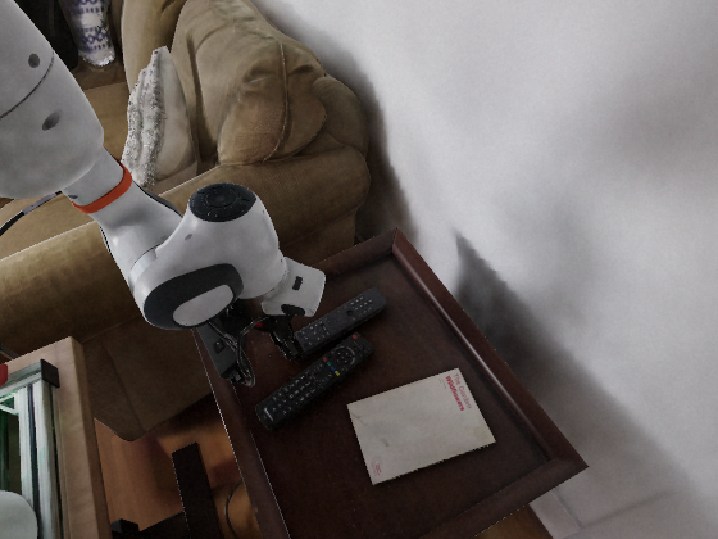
- Need the closer of the surface at (99, 520) and the surface at (396, 181) to the camera.
- the surface at (99, 520)
- The surface at (307, 377) closer than the surface at (83, 152)?
- no
- From where the camera stands, is the surface at (555, 35) or the white book at (414, 440) closer?
- the surface at (555, 35)
- Let me know whether the black remote at (339, 362) is farther from the camera than 100 centimeters.
- no
- Camera distance of the surface at (501, 330) (cm)? Round it.
- ~93 centimeters
- From where this photo was taken, how far away is the surface at (328, 488) (cm)? Round it.
- ~64 centimeters
